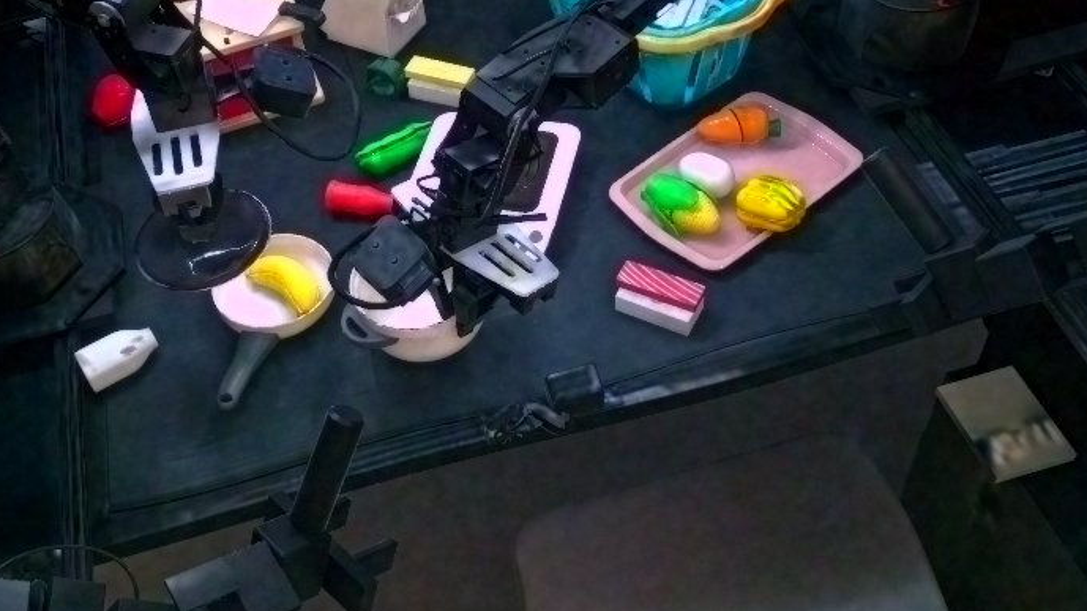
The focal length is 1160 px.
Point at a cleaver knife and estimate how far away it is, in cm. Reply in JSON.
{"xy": [226, 13], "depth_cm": 123.5}
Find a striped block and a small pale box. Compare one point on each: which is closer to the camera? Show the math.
Striped block: pixel (677, 292), depth ≈ 102.5 cm
Small pale box: pixel (1034, 438), depth ≈ 116.6 cm
Comparison: 102.5 < 116.6
Answer: striped block
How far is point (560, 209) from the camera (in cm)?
115.3
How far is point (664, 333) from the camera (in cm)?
103.8
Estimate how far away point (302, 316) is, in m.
1.056
